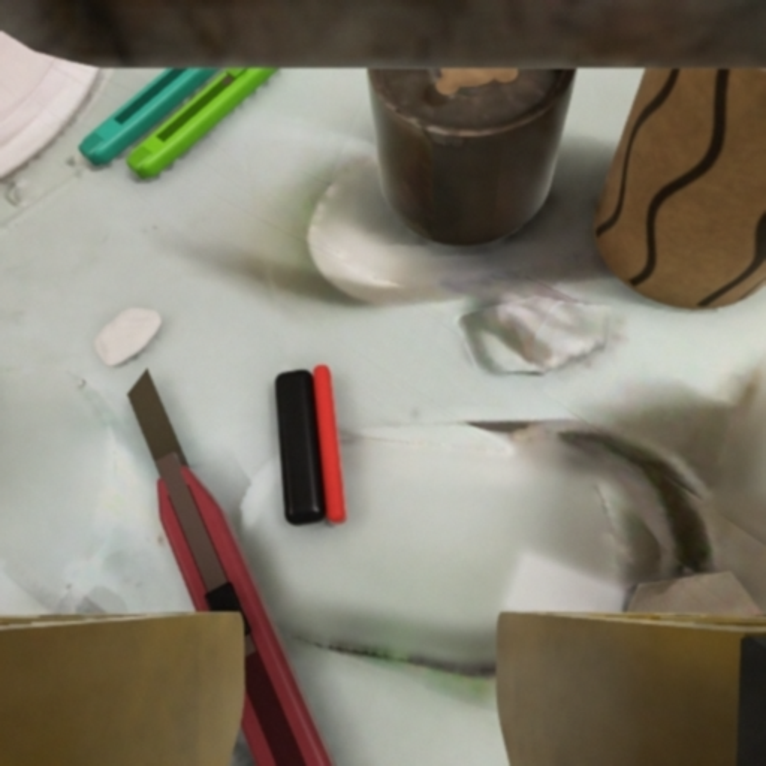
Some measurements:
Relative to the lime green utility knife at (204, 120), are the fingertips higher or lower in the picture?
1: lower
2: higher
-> 1: lower
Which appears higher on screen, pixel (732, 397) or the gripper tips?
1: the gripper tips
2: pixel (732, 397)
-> 2: pixel (732, 397)
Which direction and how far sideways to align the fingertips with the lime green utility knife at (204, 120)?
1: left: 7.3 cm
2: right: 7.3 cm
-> 1: left: 7.3 cm
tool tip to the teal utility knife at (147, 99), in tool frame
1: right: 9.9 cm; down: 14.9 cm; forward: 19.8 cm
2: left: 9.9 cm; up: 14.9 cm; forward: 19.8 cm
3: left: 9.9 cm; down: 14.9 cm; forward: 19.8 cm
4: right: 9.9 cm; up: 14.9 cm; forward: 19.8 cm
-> 2: left: 9.9 cm; up: 14.9 cm; forward: 19.8 cm
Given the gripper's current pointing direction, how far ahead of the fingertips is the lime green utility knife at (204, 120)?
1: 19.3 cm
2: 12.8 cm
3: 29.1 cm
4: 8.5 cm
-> 1: 19.3 cm
